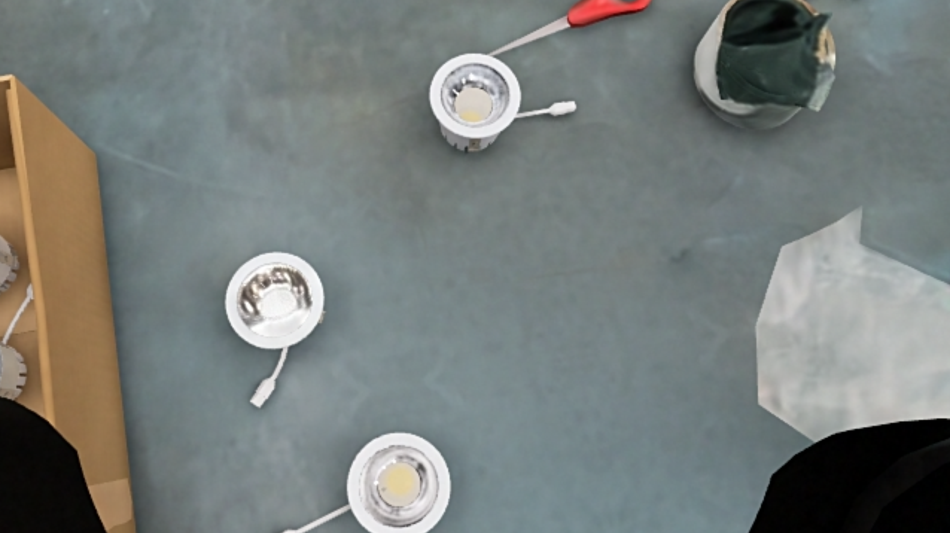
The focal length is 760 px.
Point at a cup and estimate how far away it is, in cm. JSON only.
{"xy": [775, 43], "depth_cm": 55.2}
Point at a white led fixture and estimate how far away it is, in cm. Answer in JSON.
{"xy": [399, 496], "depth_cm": 49.4}
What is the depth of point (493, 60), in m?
0.554
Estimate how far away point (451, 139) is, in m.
0.576
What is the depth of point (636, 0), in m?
0.621
